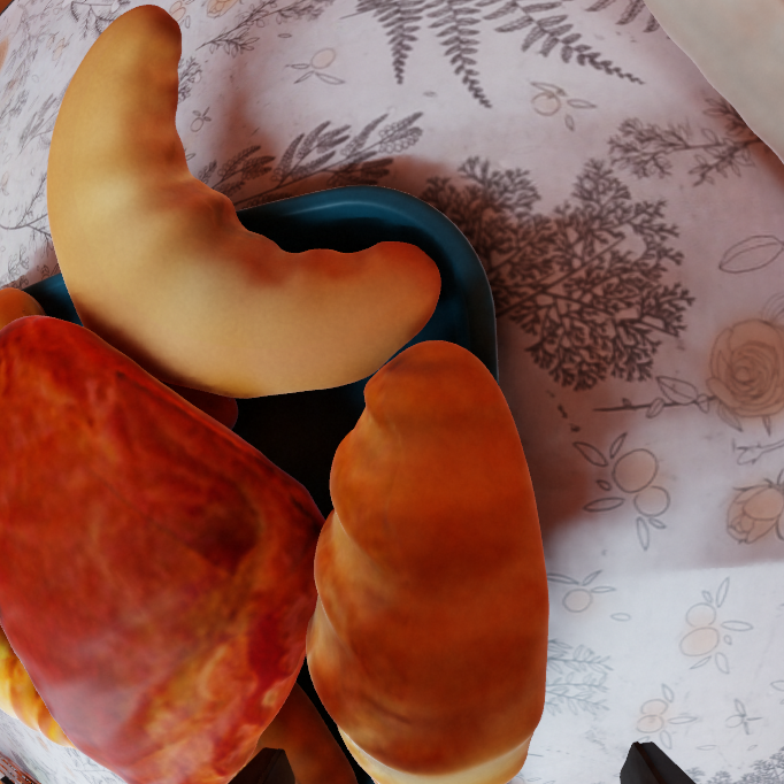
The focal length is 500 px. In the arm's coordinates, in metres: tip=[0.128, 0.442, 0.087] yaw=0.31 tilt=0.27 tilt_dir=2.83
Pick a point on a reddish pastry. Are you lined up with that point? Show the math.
Reddish pastry: at (90, 479)
Going straight down, the gripper lands at: (488, 668)
Gap right in the picture ≈ -0.083 m
Gap up in the picture ≈ 0.063 m
Picture right, in the arm's axes = (cos(yaw), sin(yaw)) = (cos(0.31), sin(0.31)) = (0.952, 0.305)
Picture up, in the arm's axes = (-sin(yaw), cos(yaw)) = (-0.305, 0.952)
Move = gap right × picture right + gap up × picture up = -0.083 × (0.952, 0.305) + 0.063 × (-0.305, 0.952) = (-0.098, 0.035) m
New position = tip + move = (0.128, 0.442) + (-0.098, 0.035) = (0.030, 0.477) m
Length of the move = √((-0.098)² + 0.035²) = 0.104 m
Lined up (within 0.02 m)? 0.104 ≥ 0.02, so no
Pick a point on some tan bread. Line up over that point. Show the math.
Tan bread: at (120, 196)
Going straight down, the gripper lands at: (488, 668)
Gap right in the picture ≈ -0.081 m
Gap up in the picture ≈ 0.127 m
Picture right, in the arm's axes = (cos(yaw), sin(yaw)) = (cos(0.31), sin(0.31)) = (0.952, 0.305)
Picture up, in the arm's axes = (-sin(yaw), cos(yaw)) = (-0.305, 0.952)
Move = gap right × picture right + gap up × picture up = -0.081 × (0.952, 0.305) + 0.127 × (-0.305, 0.952) = (-0.116, 0.096) m
New position = tip + move = (0.128, 0.442) + (-0.116, 0.096) = (0.012, 0.538) m
Length of the move = √((-0.116)² + 0.096²) = 0.151 m
Lined up before moving (within 0.02 m)? 0.151 ≥ 0.02, so no
